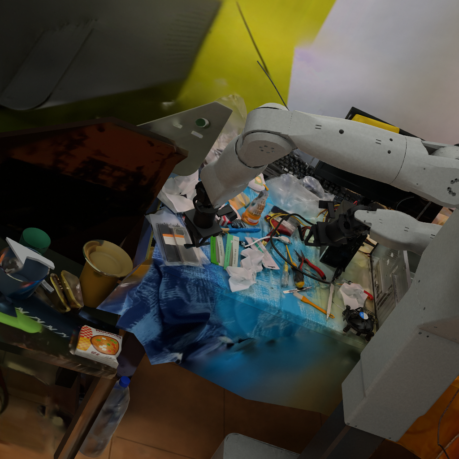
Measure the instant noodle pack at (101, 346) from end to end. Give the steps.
Real span ~ 12.9 cm
Edges: (77, 340), (120, 352)
Span in the image = sqrt((120 - 77)**2 + (352 - 340)**2) = 45 px
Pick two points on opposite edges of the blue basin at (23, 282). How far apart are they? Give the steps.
Real span ~ 15.4 cm
Edges: (9, 298), (32, 248)
Span in the image = sqrt((32 - 9)**2 + (298 - 248)**2) = 55 px
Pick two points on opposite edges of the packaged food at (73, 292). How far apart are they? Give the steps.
Real span ~ 12.8 cm
Edges: (65, 270), (80, 311)
Span in the image = sqrt((80 - 65)**2 + (311 - 270)**2) = 44 px
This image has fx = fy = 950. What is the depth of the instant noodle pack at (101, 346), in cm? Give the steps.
Distance = focal length * real span / span in the image = 950 * 12.9 / 45 = 272.3 cm
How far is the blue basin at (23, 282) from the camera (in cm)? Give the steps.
Distance = focal length * real span / span in the image = 950 * 15.4 / 55 = 266.0 cm
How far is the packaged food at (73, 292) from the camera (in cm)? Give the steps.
Distance = focal length * real span / span in the image = 950 * 12.8 / 44 = 276.4 cm
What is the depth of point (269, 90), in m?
3.336
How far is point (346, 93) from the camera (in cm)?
331.9
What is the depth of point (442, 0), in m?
3.098
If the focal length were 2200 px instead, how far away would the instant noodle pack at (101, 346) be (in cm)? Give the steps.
Distance = focal length * real span / span in the image = 2200 * 12.9 / 45 = 630.7 cm
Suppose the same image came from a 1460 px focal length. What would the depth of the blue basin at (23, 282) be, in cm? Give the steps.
Distance = focal length * real span / span in the image = 1460 * 15.4 / 55 = 408.8 cm
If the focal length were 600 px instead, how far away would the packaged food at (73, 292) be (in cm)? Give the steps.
Distance = focal length * real span / span in the image = 600 * 12.8 / 44 = 174.5 cm
